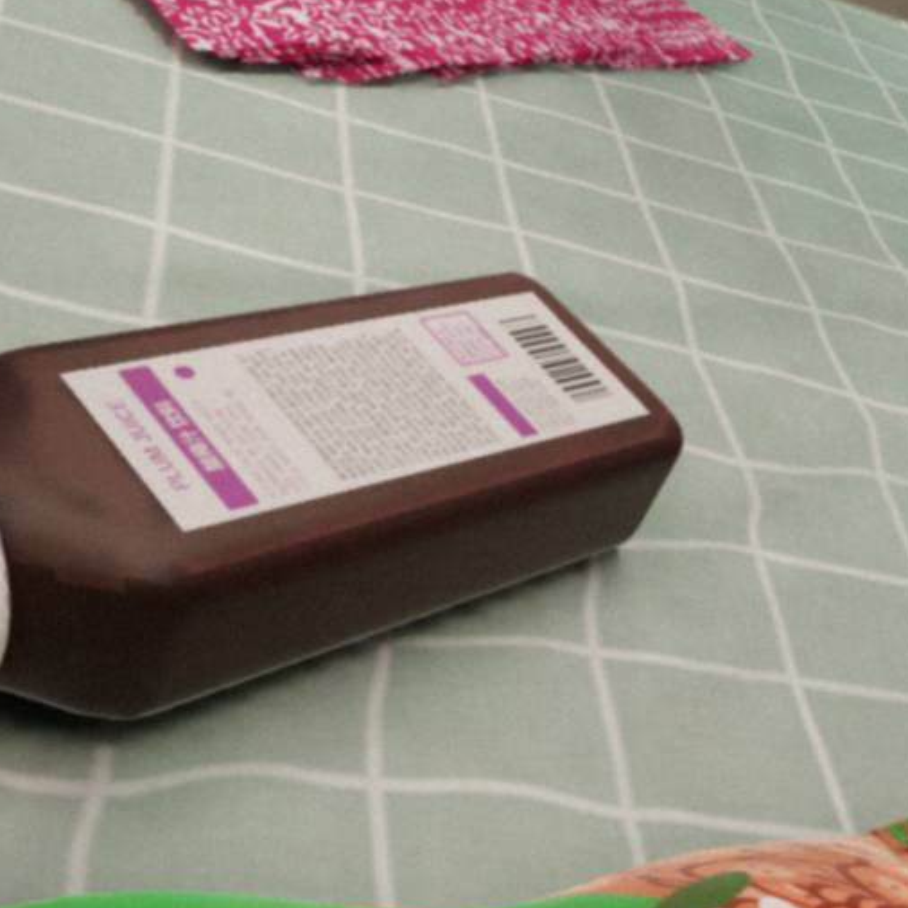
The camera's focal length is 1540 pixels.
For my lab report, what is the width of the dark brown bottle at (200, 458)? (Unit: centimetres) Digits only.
6.5
